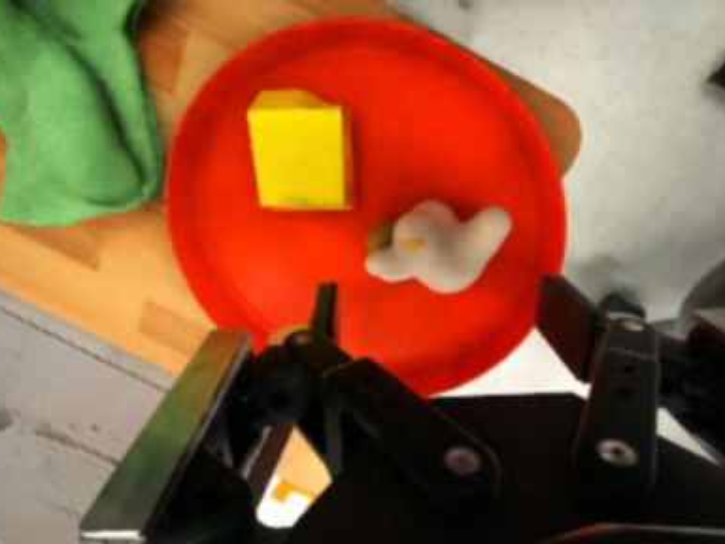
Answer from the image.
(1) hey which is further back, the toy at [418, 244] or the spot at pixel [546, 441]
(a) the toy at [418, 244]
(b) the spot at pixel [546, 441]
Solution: a
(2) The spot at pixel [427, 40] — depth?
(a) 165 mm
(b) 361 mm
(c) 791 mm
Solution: a
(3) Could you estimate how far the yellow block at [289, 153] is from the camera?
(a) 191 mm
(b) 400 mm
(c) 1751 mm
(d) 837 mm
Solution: a
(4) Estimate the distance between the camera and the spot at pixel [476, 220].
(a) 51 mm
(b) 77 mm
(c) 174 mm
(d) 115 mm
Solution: c
